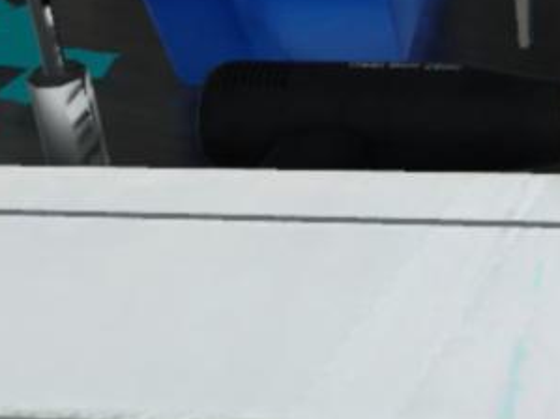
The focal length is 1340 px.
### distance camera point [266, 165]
~74.9 centimetres

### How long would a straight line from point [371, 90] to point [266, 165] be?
~7.6 centimetres

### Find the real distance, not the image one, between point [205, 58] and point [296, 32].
~7.4 centimetres

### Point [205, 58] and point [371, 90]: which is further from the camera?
Point [205, 58]

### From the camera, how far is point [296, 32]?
~86.0 centimetres

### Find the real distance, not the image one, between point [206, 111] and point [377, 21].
~13.2 centimetres

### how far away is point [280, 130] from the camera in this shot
~77.6 centimetres

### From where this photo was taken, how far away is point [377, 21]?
~84.0 centimetres

